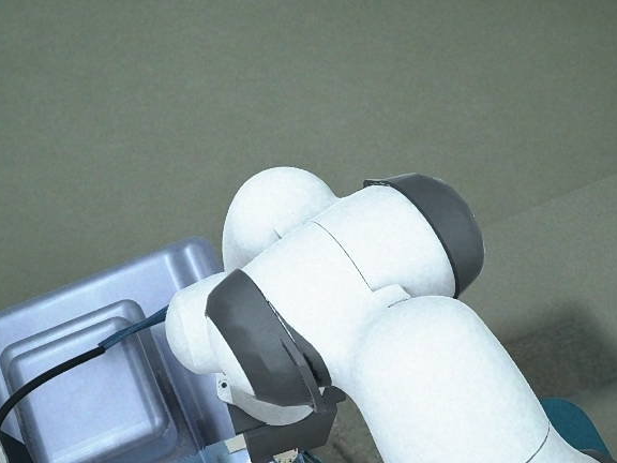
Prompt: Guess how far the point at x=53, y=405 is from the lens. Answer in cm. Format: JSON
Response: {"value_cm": 121.6}

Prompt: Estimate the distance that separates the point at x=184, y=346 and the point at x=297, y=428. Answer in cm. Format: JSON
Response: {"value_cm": 45.0}

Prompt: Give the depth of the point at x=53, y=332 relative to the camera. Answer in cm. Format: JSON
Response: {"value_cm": 133.5}

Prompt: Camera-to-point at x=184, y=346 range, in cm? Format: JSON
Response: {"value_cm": 89.7}

